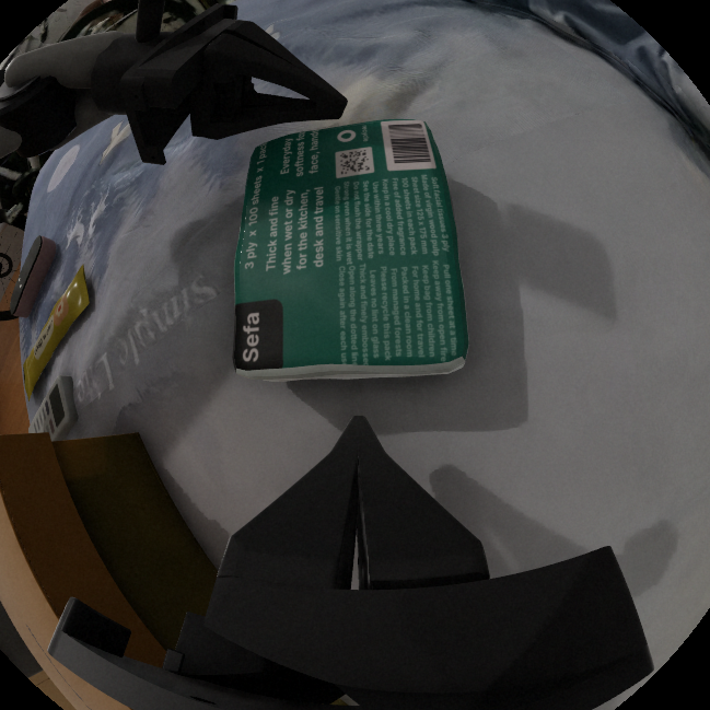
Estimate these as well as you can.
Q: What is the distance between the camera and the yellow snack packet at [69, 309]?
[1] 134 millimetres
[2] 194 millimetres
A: [2]
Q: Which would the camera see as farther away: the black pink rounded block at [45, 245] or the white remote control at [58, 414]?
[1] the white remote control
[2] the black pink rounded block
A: [2]
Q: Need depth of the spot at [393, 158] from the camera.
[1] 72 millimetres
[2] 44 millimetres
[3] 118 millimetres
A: [3]
